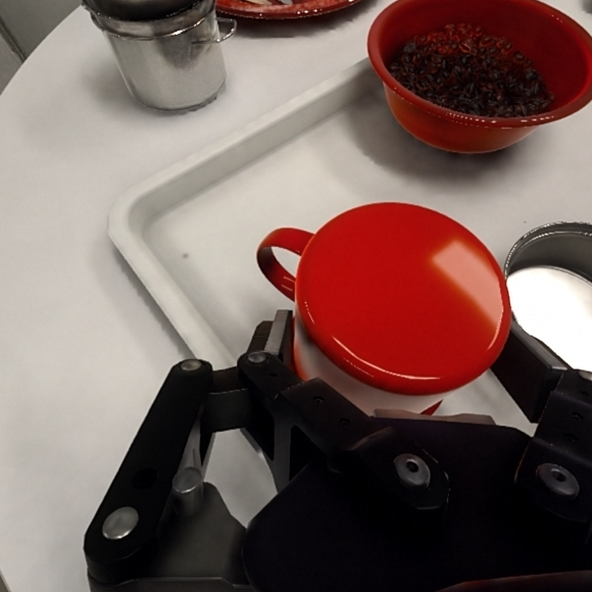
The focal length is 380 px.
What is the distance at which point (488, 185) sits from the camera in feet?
0.912

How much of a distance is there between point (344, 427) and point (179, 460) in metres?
0.035

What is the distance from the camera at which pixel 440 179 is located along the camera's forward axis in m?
0.281

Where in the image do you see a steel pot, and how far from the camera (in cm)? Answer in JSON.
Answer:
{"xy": [150, 23], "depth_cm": 25.5}

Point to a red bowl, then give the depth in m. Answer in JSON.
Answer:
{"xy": [414, 12], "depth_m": 0.293}

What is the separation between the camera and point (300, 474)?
0.261 ft

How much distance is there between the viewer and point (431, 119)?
0.819 feet

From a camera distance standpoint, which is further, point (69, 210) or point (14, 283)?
point (69, 210)

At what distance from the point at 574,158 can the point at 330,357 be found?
0.291m

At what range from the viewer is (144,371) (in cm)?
23.1

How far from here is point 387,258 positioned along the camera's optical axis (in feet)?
0.468

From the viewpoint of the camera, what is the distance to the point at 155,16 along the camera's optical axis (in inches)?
10.02

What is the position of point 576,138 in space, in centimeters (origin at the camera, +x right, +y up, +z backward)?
(22.8, 12.9, -29.7)

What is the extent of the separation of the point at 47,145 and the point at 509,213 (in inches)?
14.49

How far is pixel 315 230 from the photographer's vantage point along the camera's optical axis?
26.3cm

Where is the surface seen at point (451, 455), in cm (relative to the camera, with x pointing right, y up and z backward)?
(3.4, -3.5, -8.5)

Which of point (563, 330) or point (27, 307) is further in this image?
point (27, 307)

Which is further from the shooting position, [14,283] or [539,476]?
[14,283]

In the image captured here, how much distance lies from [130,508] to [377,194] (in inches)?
9.94
